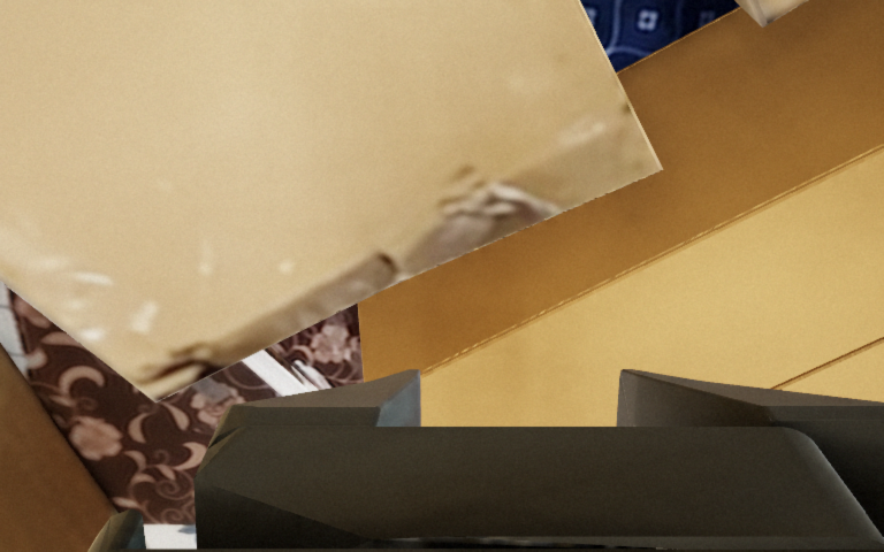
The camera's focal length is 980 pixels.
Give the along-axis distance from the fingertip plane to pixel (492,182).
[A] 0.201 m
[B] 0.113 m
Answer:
[B] 0.113 m
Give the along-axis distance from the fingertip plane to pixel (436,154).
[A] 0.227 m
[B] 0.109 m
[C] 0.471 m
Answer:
[B] 0.109 m
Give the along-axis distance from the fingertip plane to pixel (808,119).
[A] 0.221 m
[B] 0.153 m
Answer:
[B] 0.153 m
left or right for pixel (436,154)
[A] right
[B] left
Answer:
[B] left
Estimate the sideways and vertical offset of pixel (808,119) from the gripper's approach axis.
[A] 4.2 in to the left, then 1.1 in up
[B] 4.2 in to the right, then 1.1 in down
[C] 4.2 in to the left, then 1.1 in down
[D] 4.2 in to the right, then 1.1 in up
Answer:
[D] 4.2 in to the right, then 1.1 in up
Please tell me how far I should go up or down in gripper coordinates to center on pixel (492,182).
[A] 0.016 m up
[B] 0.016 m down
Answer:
[A] 0.016 m up
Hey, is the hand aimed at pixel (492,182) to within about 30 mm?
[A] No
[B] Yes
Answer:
[B] Yes
